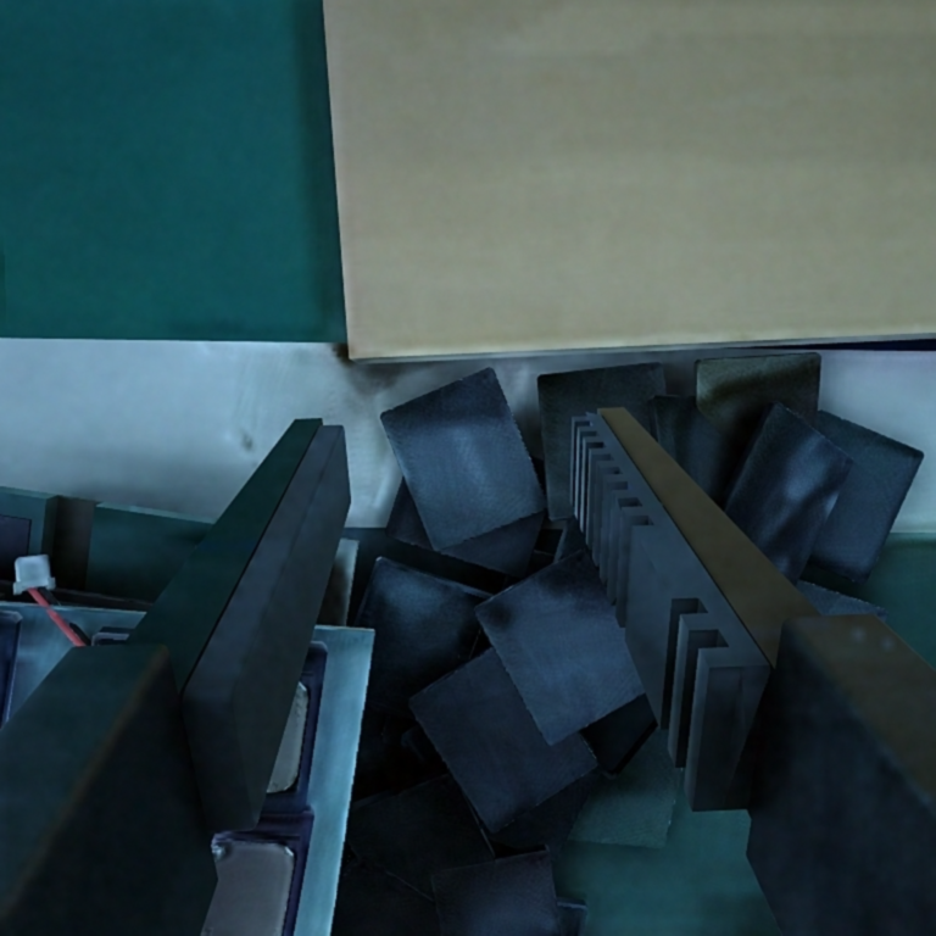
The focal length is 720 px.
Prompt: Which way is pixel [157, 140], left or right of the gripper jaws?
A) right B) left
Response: B

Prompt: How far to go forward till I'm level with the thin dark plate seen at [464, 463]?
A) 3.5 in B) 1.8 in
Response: B

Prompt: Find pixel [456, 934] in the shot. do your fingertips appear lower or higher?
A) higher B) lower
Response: A

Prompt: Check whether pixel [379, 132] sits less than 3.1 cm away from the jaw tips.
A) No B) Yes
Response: A

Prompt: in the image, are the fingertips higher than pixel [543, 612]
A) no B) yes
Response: B

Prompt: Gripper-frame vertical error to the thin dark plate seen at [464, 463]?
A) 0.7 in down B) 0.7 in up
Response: A

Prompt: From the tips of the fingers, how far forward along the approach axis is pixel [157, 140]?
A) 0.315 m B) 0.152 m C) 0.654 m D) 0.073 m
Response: D

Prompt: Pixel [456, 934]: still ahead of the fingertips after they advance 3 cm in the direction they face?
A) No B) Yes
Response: A

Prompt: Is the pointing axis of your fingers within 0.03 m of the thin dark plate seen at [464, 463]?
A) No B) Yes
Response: B

